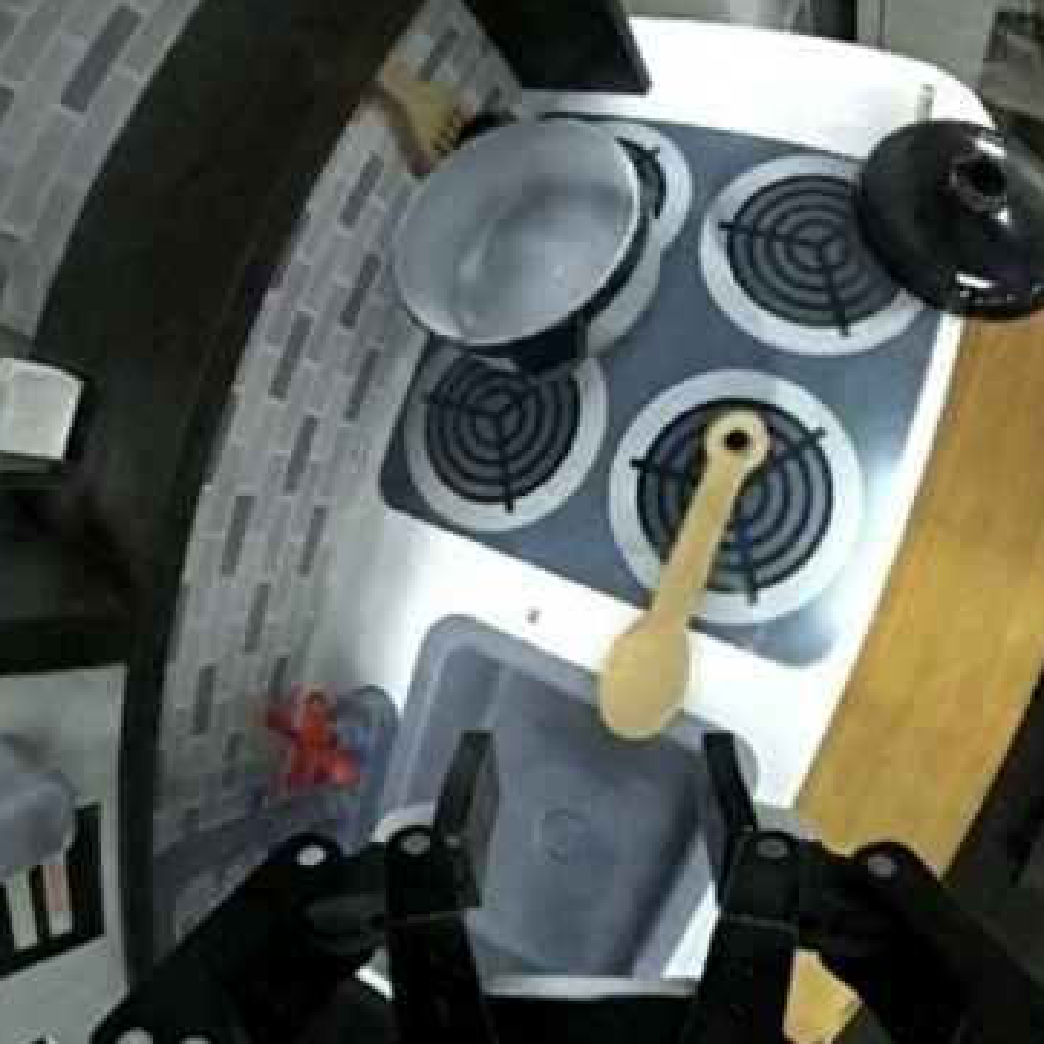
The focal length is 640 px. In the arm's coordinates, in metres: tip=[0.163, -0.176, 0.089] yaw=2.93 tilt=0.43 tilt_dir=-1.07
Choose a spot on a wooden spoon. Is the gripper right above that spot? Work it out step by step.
Wooden spoon: at (641, 650)
Spot straight below the gripper: (697, 676)
Error right in the image: about -0.023 m
Error up in the image: about 0.013 m
Image right, in the arm's axes = (cos(yaw), sin(yaw)) = (cos(2.93), sin(2.93)) = (-0.978, 0.210)
Image up, in the arm's axes = (-sin(yaw), cos(yaw)) = (-0.210, -0.978)
Move = error right * image right + error up * image up = -0.023 * (-0.978, 0.210) + 0.013 * (-0.210, -0.978) = (0.020, -0.018) m
New position = tip + move = (0.163, -0.176) + (0.020, -0.018) = (0.183, -0.194) m
Length of the move = sqrt(0.020^2 + (-0.018)^2) = 0.027 m
Lined up (within 0.02 m)? 0.027 >= 0.02, so no
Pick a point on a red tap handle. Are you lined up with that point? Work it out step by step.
Red tap handle: at (321, 739)
Spot straight below the gripper: (697, 676)
Error right in the image: about -0.180 m
Error up in the image: about -0.036 m
Image right, in the arm's axes = (cos(yaw), sin(yaw)) = (cos(2.93), sin(2.93)) = (-0.978, 0.210)
Image up, in the arm's axes = (-sin(yaw), cos(yaw)) = (-0.210, -0.978)
Move = error right * image right + error up * image up = -0.180 * (-0.978, 0.210) + (-0.036) * (-0.210, -0.978) = (0.184, -0.003) m
New position = tip + move = (0.163, -0.176) + (0.184, -0.003) = (0.347, -0.179) m
Length of the move = sqrt(0.184^2 + (-0.003)^2) = 0.184 m
Lined up (within 0.02 m)? 0.184 >= 0.02, so no
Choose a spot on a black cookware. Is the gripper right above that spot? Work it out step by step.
Black cookware: at (941, 191)
Spot straight below the gripper: (697, 676)
Error right in the image: about 0.127 m
Error up in the image: about 0.225 m
Image right, in the arm's axes = (cos(yaw), sin(yaw)) = (cos(2.93), sin(2.93)) = (-0.978, 0.210)
Image up, in the arm's axes = (-sin(yaw), cos(yaw)) = (-0.210, -0.978)
Move = error right * image right + error up * image up = 0.127 * (-0.978, 0.210) + 0.225 * (-0.210, -0.978) = (-0.171, -0.193) m
New position = tip + move = (0.163, -0.176) + (-0.171, -0.193) = (-0.008, -0.369) m
Length of the move = sqrt((-0.171)^2 + (-0.193)^2) = 0.258 m
Lined up (within 0.02 m)? 0.258 >= 0.02, so no
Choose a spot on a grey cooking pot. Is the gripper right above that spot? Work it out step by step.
Grey cooking pot: at (511, 281)
Spot straight below the gripper: (697, 676)
Error right in the image: about -0.095 m
Error up in the image: about 0.206 m
Image right, in the arm's axes = (cos(yaw), sin(yaw)) = (cos(2.93), sin(2.93)) = (-0.978, 0.210)
Image up, in the arm's axes = (-sin(yaw), cos(yaw)) = (-0.210, -0.978)
Move = error right * image right + error up * image up = -0.095 * (-0.978, 0.210) + 0.206 * (-0.210, -0.978) = (0.050, -0.221) m
New position = tip + move = (0.163, -0.176) + (0.050, -0.221) = (0.213, -0.397) m
Length of the move = sqrt(0.050^2 + (-0.221)^2) = 0.227 m
Lined up (within 0.02 m)? 0.227 >= 0.02, so no
